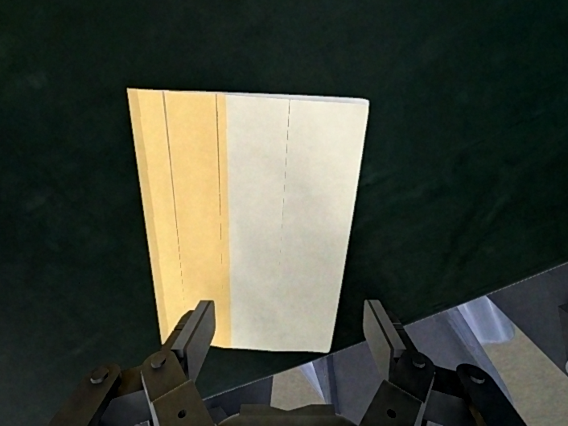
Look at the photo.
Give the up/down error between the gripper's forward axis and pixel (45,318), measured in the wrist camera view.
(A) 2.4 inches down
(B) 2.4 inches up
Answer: (A)
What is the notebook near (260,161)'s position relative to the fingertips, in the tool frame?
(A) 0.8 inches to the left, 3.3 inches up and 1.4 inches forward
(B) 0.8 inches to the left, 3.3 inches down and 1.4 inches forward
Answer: (A)
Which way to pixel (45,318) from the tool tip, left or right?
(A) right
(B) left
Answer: (B)
